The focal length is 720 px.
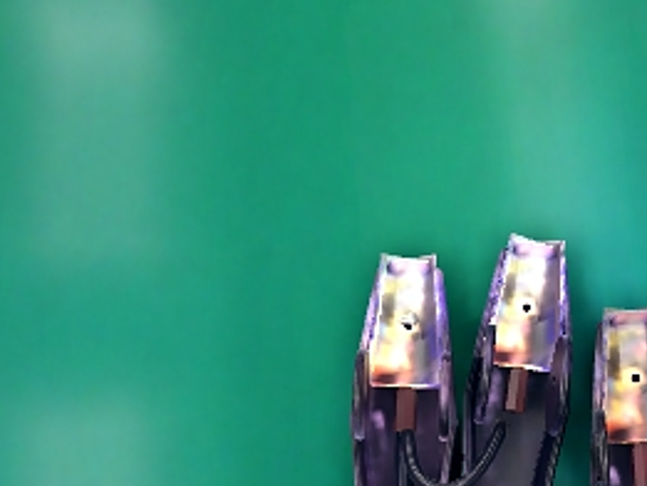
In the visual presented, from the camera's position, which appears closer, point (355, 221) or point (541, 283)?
point (541, 283)

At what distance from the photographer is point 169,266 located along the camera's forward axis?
0.787 feet

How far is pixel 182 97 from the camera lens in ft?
0.856

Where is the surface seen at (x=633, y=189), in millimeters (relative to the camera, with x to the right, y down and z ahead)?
(100, -18, 225)

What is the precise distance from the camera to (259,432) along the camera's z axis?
0.217 m

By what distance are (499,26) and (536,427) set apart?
138mm

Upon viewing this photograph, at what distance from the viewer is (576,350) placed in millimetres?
210

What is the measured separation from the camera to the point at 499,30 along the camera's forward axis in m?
0.253

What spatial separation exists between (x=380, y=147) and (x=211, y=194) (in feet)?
0.186

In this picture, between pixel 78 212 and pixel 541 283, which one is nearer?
pixel 541 283

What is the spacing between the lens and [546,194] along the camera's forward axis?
0.229m

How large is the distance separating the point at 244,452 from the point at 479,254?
0.094 meters

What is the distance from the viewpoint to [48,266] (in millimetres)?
246

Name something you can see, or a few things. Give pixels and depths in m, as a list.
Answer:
- dark purple cable clamp [506,420]: 0.203 m

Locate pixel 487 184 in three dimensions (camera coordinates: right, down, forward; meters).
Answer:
(0.053, -0.019, 0.234)

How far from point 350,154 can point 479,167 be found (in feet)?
0.139

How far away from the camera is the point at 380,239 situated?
0.763 ft
